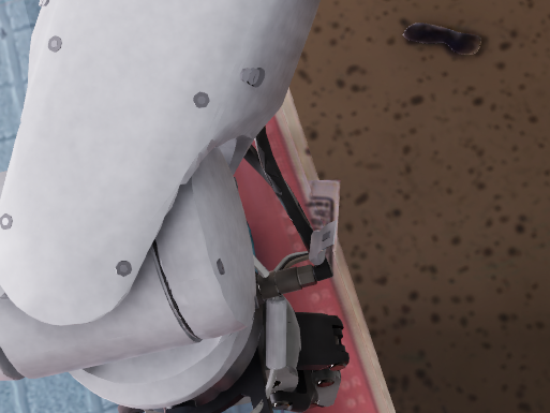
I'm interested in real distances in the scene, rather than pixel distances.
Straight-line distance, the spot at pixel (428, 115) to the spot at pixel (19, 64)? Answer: approx. 89.9 cm
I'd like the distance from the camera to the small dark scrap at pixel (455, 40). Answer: approx. 194.1 cm
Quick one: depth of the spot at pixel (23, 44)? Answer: approx. 106.7 cm
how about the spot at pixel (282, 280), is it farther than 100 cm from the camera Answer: no
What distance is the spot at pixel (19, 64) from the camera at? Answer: approx. 106.3 cm
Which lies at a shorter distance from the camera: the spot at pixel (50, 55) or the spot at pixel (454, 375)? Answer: the spot at pixel (50, 55)
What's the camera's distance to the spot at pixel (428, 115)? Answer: approx. 191.3 cm
